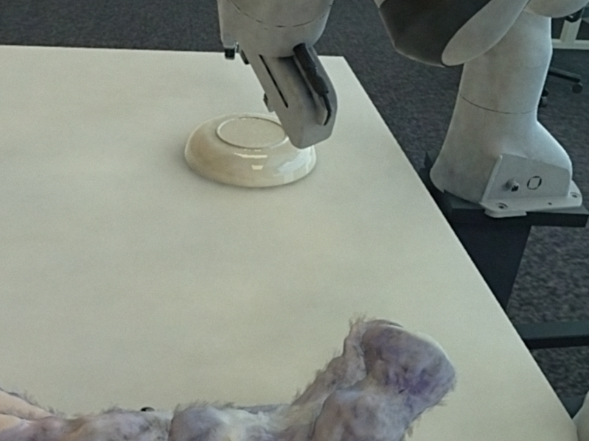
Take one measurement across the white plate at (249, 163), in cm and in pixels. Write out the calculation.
True size ≈ 17.3 cm
Edges: (186, 146), (315, 154)
Apparent size = √((315 − 186)² + (154 − 146)²) = 129 px
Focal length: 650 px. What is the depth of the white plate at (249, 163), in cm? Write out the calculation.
Depth = focal length × true size ÷ apparent size = 650 × 17.3 ÷ 129 = 87.2 cm
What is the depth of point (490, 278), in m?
0.990
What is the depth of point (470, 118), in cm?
89.3
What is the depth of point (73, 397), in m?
0.521
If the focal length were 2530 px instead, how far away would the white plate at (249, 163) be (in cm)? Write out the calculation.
Depth = focal length × true size ÷ apparent size = 2530 × 17.3 ÷ 129 = 339.3 cm
